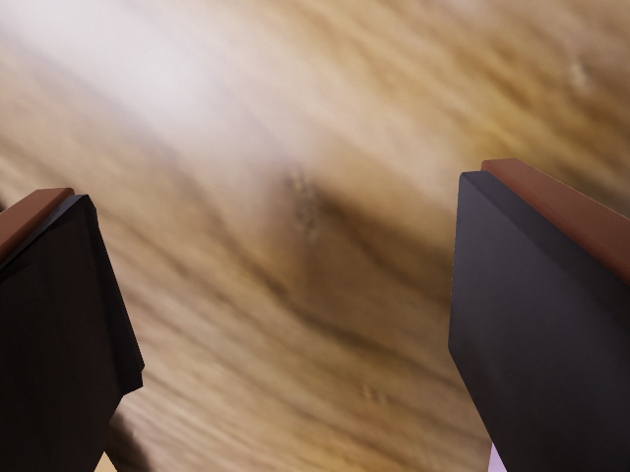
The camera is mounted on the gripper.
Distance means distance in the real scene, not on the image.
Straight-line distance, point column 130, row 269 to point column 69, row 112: 3.2 centimeters.
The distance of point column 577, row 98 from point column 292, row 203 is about 5.4 centimeters.
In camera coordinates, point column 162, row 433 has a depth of 11.9 centimeters.
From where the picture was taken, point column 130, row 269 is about 10.7 centimeters away.
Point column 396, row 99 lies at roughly 9.5 centimeters from the camera.
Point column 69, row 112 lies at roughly 9.8 centimeters from the camera.
